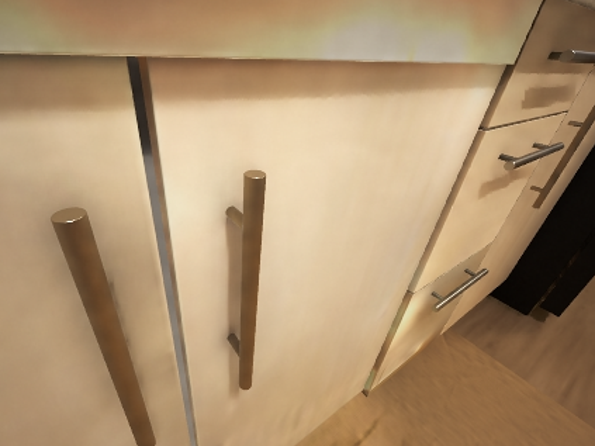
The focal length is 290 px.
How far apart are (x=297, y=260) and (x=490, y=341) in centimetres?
104.7

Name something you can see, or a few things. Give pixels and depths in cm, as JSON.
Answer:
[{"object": "drawer", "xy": [484, 192], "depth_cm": 49.3}]

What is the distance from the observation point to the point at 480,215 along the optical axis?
0.542 metres

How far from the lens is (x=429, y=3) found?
214 mm

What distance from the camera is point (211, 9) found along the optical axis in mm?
123

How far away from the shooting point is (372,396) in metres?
0.811

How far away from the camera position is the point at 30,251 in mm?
121

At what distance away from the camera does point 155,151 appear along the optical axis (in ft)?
0.478

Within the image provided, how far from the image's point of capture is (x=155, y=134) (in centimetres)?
13.8

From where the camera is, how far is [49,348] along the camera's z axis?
0.488 ft

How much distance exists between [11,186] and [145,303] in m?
0.101

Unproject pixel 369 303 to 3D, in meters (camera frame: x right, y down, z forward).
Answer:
(0.096, 0.116, 0.439)

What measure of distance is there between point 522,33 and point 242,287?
0.366m

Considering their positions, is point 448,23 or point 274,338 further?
point 274,338

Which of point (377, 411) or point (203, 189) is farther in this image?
point (377, 411)

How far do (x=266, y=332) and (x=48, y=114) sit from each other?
25.3 cm

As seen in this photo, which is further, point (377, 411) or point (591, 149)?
point (591, 149)

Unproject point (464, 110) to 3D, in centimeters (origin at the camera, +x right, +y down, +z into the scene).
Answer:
(17.1, -11.9, 33.9)
